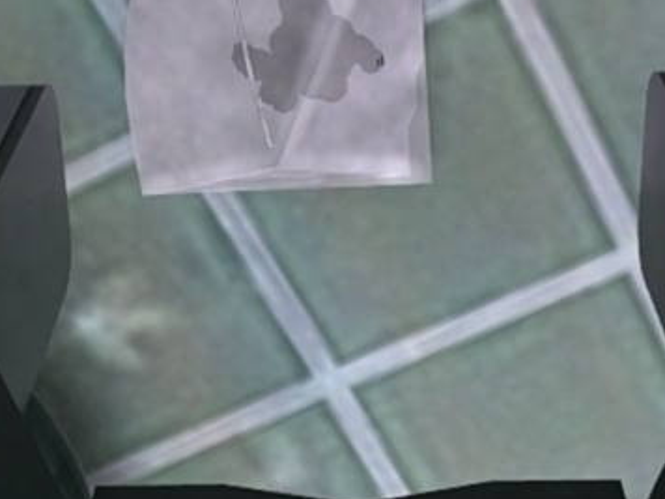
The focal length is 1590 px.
The point at (x=299, y=313) lies at roughly 0.236 meters from the camera.
The real-world distance between the point at (x=466, y=6) and the point at (x=254, y=339) is approximately 0.060 meters.
The point at (x=516, y=55) lies at roughly 0.217 meters from the camera.
Measured from the camera, the point at (x=490, y=385) is 0.242 meters away.
The point at (x=454, y=204) lies at roughly 0.228 meters from the camera.
The point at (x=525, y=402) and the point at (x=516, y=55) sit about 0.056 meters from each other.
The point at (x=299, y=313) and the point at (x=490, y=385) sit about 0.031 meters from each other.
The picture puts the point at (x=466, y=6) at a depth of 0.214 meters.
